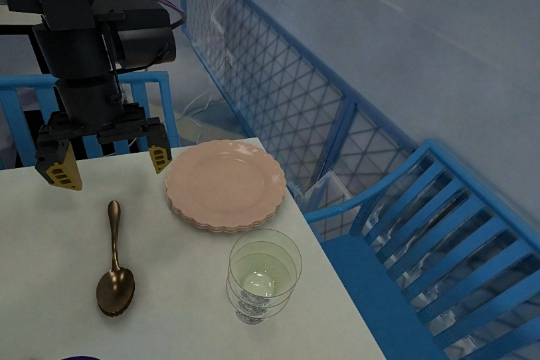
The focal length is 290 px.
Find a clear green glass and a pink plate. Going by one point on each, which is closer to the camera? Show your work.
Clear green glass: pixel (253, 270), depth ≈ 39.9 cm
Pink plate: pixel (230, 173), depth ≈ 59.3 cm
Comparison: 39.9 < 59.3
Closer to the camera: clear green glass
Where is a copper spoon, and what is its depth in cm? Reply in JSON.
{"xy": [115, 293], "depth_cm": 39.1}
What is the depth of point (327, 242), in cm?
89.4
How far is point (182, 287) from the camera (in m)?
0.43
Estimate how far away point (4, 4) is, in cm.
24.3
